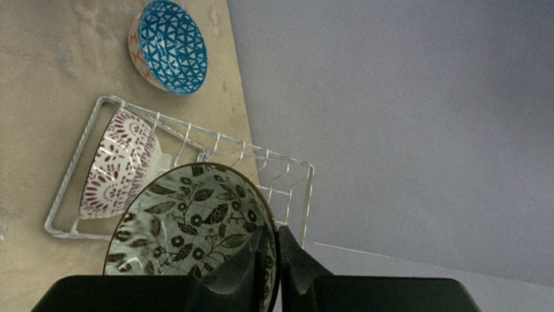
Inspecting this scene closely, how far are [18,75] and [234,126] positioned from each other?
1.184 feet

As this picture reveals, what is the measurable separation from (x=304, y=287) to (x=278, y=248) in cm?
6.7

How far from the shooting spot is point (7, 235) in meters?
0.23

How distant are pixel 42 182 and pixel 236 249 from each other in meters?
0.22

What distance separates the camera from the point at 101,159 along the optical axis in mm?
206

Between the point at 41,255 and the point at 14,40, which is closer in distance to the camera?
the point at 14,40

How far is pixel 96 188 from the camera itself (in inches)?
8.17

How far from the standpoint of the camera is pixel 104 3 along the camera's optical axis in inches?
11.78

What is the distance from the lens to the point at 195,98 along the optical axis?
446mm

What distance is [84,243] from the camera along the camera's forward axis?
29.1 cm

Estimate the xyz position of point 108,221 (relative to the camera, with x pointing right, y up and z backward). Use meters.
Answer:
(-0.215, -0.083, -0.316)

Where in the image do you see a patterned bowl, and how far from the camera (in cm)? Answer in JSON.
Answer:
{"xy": [161, 62], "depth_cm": 36.4}

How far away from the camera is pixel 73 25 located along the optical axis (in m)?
0.27

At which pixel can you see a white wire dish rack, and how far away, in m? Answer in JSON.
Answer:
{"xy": [68, 174], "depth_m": 0.264}

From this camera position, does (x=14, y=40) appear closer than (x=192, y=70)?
Yes

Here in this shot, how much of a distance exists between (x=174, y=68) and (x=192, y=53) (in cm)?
3.5

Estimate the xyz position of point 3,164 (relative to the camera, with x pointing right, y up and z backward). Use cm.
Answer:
(-25.0, -0.8, -22.7)

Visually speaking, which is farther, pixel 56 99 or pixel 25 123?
pixel 56 99

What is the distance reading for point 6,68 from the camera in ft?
0.74

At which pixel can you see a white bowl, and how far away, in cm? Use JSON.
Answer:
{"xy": [107, 187], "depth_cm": 21.2}
